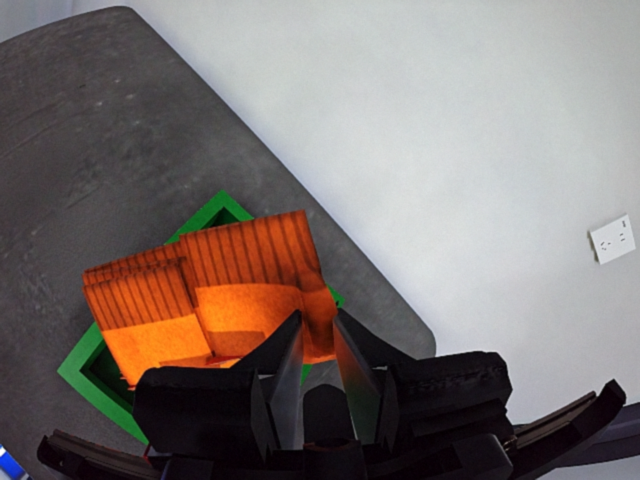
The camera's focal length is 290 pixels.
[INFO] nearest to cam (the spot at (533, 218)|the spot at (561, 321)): the spot at (533, 218)
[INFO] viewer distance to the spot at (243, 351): 0.161 m
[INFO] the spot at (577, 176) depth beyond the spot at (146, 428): 0.292 m
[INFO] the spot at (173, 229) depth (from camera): 0.442 m
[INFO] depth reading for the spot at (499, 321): 0.593 m
